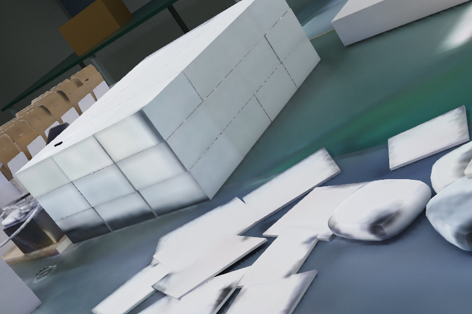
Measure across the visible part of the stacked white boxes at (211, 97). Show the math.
Physical size ≈ 51.6 cm
Opposite edges: (62, 231), (298, 21)
Apparent size = √((298 − 62)² + (231 − 21)²) = 316 px
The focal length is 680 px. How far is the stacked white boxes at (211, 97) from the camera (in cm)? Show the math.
Distance = focal length × physical size / apparent size = 680 × 51.6 / 316 = 111.0 cm
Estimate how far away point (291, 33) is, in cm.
111.4
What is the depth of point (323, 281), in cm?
58.1
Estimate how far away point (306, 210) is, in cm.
70.4
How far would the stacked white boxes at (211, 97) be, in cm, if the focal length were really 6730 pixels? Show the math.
Distance = focal length × physical size / apparent size = 6730 × 51.6 / 316 = 1098.9 cm
